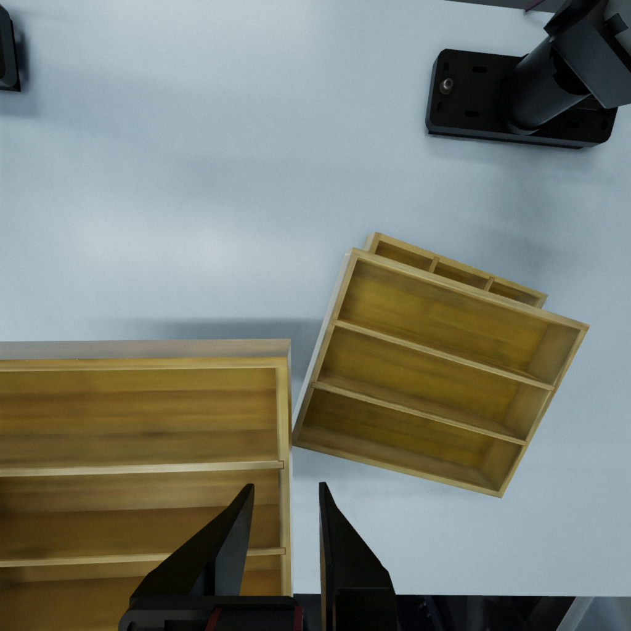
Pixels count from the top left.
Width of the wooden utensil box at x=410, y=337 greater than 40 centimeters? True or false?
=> false
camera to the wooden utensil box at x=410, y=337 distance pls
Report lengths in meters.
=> 0.285 meters
